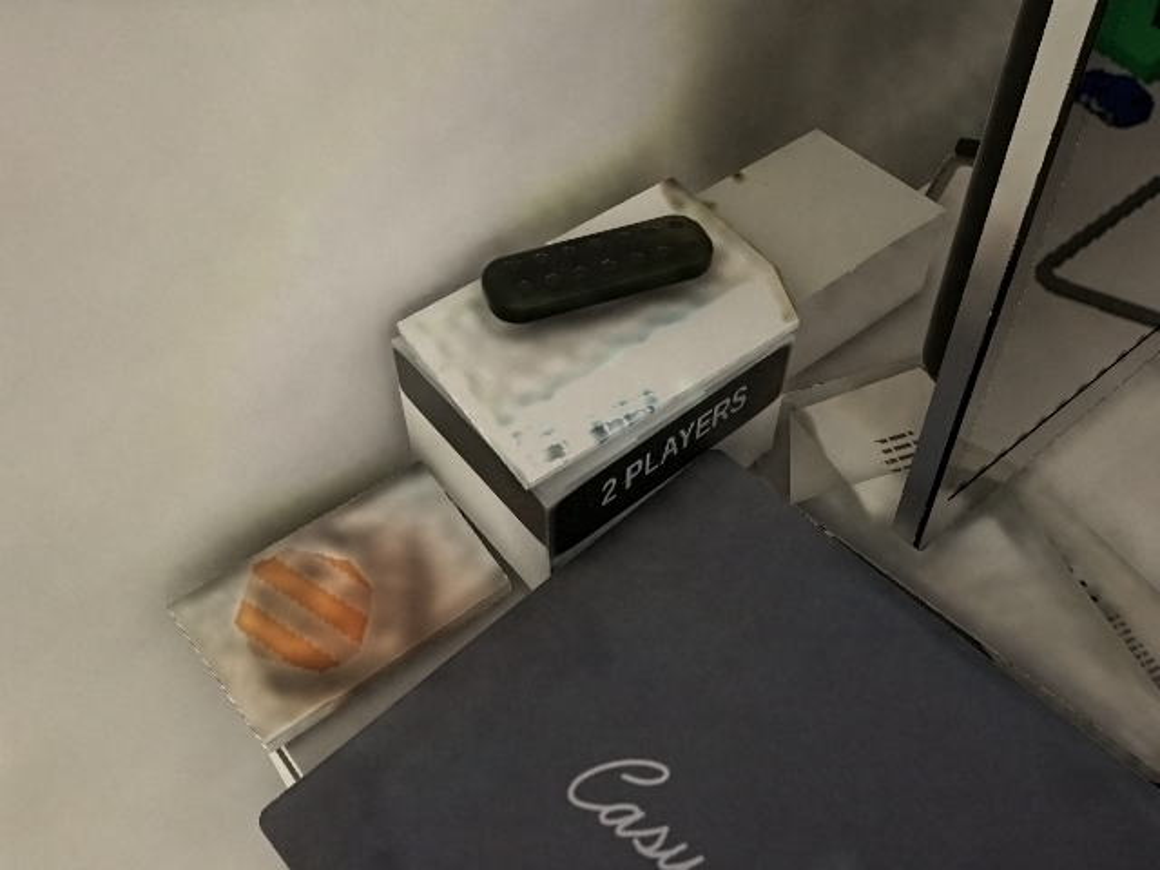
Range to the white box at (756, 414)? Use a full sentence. Relative to the camera, the white box at (756, 414) sits at a depth of 21.3 inches.
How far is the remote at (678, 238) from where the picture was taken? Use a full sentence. From the viewpoint of this photo, the remote at (678, 238) is 20.9 inches away.
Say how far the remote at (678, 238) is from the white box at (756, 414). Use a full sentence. From the remote at (678, 238) to the white box at (756, 414) it is 3.7 inches.
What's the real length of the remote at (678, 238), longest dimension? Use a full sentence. The longest side of the remote at (678, 238) is approximately 4.5 inches.
